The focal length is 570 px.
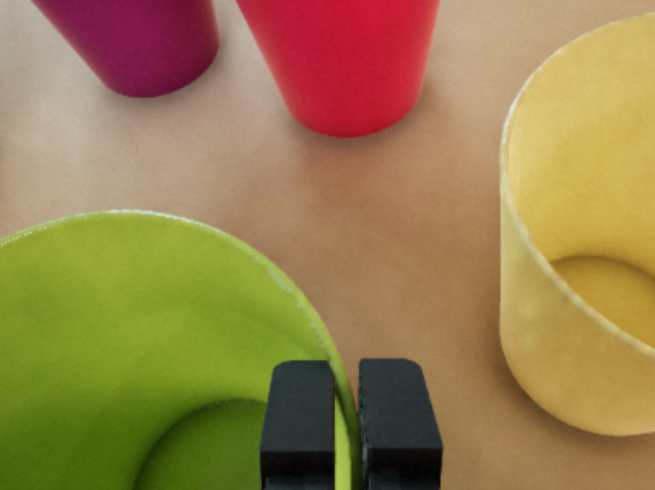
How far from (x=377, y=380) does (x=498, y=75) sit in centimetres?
17.4

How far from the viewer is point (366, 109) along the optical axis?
190 mm

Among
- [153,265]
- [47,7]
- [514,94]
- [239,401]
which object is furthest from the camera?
[514,94]

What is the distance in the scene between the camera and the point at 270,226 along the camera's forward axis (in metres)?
0.19

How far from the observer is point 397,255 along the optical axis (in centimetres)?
18.3

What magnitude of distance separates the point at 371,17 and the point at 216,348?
0.311 ft

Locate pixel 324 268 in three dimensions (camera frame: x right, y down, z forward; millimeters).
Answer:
(-1, 8, 184)

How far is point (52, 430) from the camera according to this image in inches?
4.56

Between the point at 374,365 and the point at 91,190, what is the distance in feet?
0.56

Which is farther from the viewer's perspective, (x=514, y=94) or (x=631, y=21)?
(x=514, y=94)

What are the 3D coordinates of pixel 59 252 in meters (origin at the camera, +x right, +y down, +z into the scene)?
(-0.043, 0.001, 0.091)

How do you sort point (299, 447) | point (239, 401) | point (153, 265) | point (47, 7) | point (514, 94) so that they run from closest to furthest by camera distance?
point (299, 447), point (153, 265), point (239, 401), point (47, 7), point (514, 94)

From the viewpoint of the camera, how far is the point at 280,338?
3.90 inches

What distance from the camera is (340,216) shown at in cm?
19.2

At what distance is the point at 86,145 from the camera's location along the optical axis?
22.2cm

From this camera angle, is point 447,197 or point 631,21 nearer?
point 631,21

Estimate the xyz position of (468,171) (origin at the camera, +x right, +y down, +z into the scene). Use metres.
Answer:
(0.048, -0.025, 0.195)

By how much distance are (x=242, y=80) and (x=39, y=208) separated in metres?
0.09

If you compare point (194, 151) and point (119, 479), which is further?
point (194, 151)

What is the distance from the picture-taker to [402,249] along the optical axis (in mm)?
183

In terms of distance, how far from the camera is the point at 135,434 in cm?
14.0

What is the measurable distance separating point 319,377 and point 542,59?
187 millimetres

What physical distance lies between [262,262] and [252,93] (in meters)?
0.16
